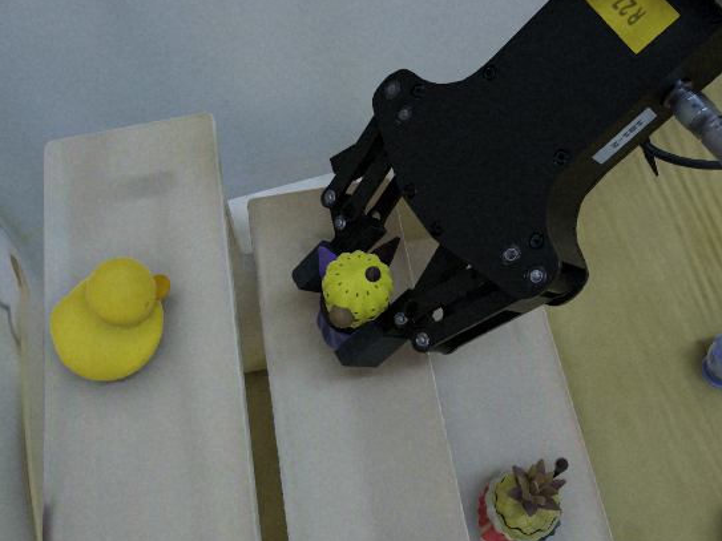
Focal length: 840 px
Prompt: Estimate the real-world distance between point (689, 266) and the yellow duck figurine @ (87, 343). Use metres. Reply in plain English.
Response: Somewhere around 0.345 meters.

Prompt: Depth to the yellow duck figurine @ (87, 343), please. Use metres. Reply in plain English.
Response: It's 0.249 meters away.

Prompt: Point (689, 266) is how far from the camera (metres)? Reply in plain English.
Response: Roughly 0.472 meters.

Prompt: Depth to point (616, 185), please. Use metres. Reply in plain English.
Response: Roughly 0.498 meters.

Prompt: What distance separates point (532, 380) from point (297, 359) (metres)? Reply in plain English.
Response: Around 0.119 meters.

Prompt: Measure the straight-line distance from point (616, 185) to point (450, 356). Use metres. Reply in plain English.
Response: It comes to 0.174 meters.

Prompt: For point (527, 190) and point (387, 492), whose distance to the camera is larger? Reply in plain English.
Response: Farther: point (387, 492)

